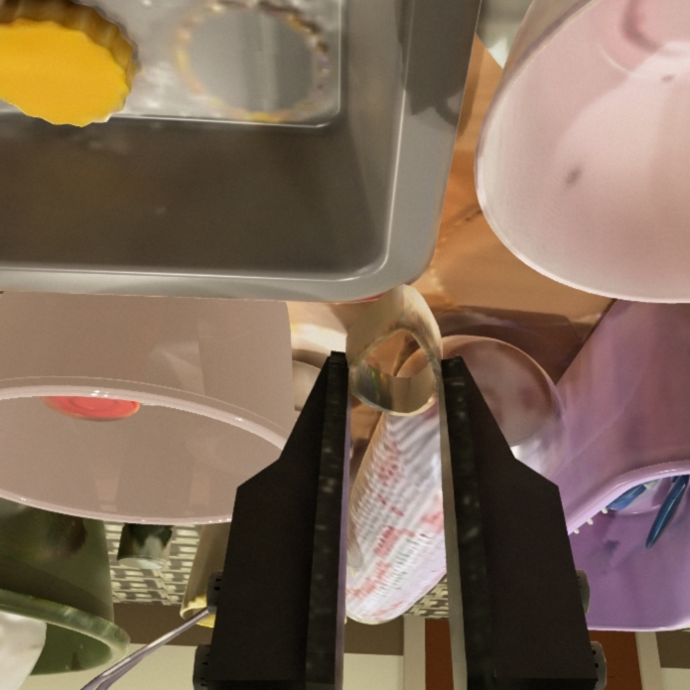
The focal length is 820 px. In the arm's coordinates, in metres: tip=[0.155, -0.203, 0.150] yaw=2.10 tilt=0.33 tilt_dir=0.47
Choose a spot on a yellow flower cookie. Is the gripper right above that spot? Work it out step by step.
Yellow flower cookie: pixel (43, 74)
Going straight down, the gripper lands at: (396, 116)
Offset right in the picture ≈ -0.090 m
Offset up in the picture ≈ -0.023 m (as if seen from straight overhead; perspective puts the point's pixel above the landing spot)
Picture right, in the arm's axes = (cos(yaw), sin(yaw)) = (cos(2.10), sin(2.10)) = (-0.505, 0.863)
Picture up, in the arm's axes = (-sin(yaw), cos(yaw)) = (-0.863, -0.505)
Move = offset right × picture right + offset up × picture up = -0.090 × (-0.505, 0.863) + (-0.023) × (-0.863, -0.505) = (0.065, -0.066) m
New position = tip + move = (0.155, -0.203) + (0.065, -0.066) = (0.220, -0.269) m
Distance to move = √(0.065² + (-0.066)²) = 0.093 m
Lined up (within 0.02 m)? 0.093 ≥ 0.02, so no
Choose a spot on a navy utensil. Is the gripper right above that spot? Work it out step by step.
Navy utensil: pixel (678, 491)
Going straight down, the gripper lands at: (396, 116)
Offset right in the picture ≈ 0.163 m
Offset up in the picture ≈ -0.324 m
Picture right, in the arm's axes = (cos(yaw), sin(yaw)) = (cos(2.10), sin(2.10)) = (-0.505, 0.863)
Picture up, in the arm's axes = (-sin(yaw), cos(yaw)) = (-0.863, -0.505)
Move = offset right × picture right + offset up × picture up = 0.163 × (-0.505, 0.863) + (-0.324) × (-0.863, -0.505) = (0.197, 0.304) m
New position = tip + move = (0.155, -0.203) + (0.197, 0.304) = (0.352, 0.101) m
Distance to move = √(0.197² + 0.304²) = 0.362 m
Lined up (within 0.02 m)? 0.362 ≥ 0.02, so no
